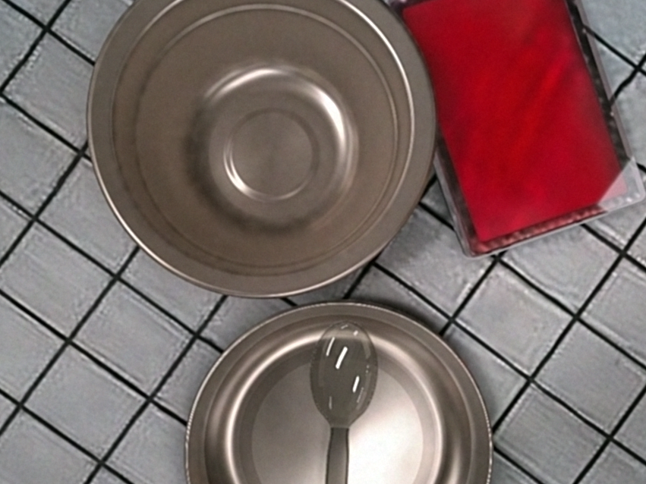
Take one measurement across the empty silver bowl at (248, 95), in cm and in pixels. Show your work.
Real size ~ 13.5 cm
Opposite edges: (86, 125), (437, 125)
Size in the image = 437 - 86 = 351 px
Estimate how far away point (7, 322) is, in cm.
22.3
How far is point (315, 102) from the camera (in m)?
0.224
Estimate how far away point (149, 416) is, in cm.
22.5
